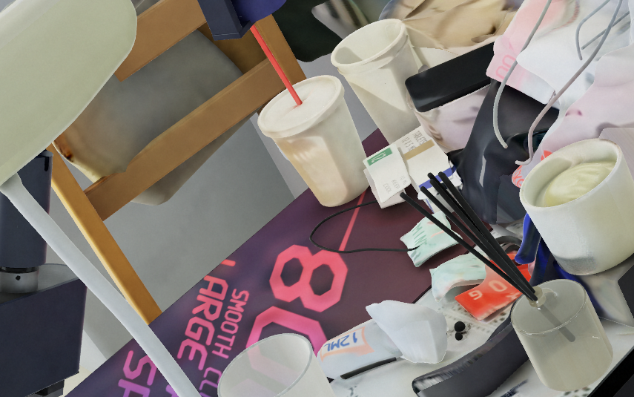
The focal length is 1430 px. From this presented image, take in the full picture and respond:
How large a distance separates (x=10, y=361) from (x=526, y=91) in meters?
0.568

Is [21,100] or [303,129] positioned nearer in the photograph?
[21,100]

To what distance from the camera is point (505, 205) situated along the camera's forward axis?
1370 mm

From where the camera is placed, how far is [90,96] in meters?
0.929

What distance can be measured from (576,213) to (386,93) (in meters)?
0.451

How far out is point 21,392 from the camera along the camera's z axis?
109.2cm

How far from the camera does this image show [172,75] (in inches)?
81.16

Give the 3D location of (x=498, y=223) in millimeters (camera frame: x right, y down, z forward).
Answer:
(176, 24, 1387)

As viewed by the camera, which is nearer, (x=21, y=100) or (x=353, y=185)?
(x=21, y=100)

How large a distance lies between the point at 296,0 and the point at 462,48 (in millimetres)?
596

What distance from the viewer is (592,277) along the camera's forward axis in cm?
117.7

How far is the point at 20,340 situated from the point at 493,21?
2.381ft

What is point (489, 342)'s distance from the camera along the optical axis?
3.915 feet

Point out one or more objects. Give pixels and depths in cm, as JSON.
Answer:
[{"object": "white candle jar", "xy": [578, 180], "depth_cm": 116.7}, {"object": "translucent plastic cup", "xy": [293, 395], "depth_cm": 113.5}, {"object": "desk lamp", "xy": [25, 89], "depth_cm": 90.0}]

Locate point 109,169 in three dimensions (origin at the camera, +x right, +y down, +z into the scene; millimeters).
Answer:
(-290, -40, 2013)

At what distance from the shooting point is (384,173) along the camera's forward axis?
4.911ft

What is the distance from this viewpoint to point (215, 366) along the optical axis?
4.655 feet

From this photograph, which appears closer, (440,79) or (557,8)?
(557,8)
